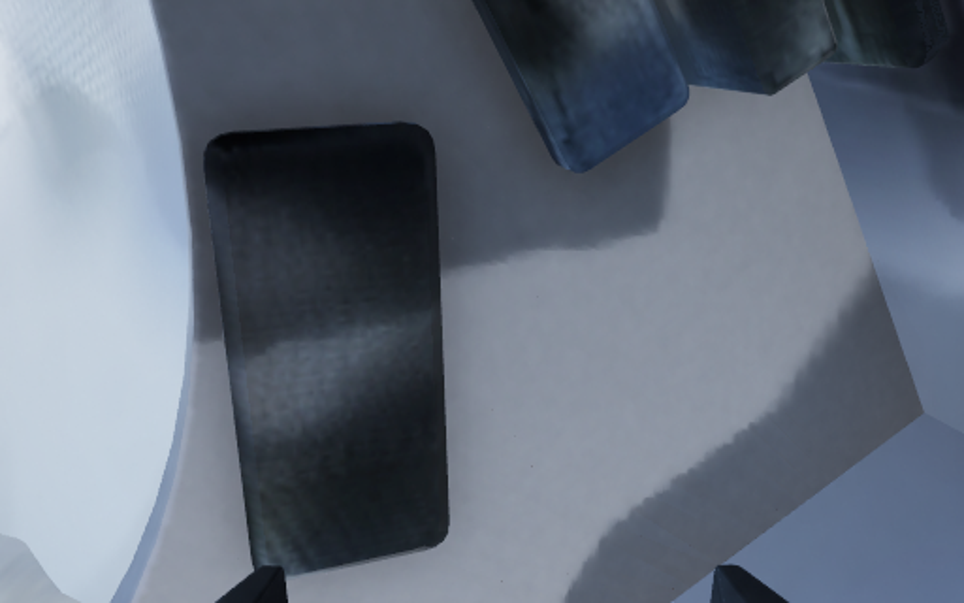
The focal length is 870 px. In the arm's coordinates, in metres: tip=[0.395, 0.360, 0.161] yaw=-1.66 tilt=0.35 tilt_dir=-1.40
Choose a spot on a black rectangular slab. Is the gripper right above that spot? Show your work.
Black rectangular slab: pixel (356, 466)
Spot straight below the gripper: (383, 401)
Gap right in the image ≈ -0.007 m
Gap up in the image ≈ -0.013 m
Image right, in the arm's axes = (cos(yaw), sin(yaw)) = (cos(-1.66), sin(-1.66)) = (-0.089, -0.996)
Image up, in the arm's axes = (-sin(yaw), cos(yaw)) = (0.996, -0.089)
Move = gap right × image right + gap up × image up = -0.007 × (-0.089, -0.996) + (-0.013) × (0.996, -0.089) = (-0.012, 0.008) m
Target = tip + move = (0.395, 0.360) + (-0.012, 0.008) = (0.383, 0.368) m
Distance to move = √((-0.012)² + 0.008²) = 0.014 m
Lined up (within 0.02 m)? 0.014 < 0.02, so yes
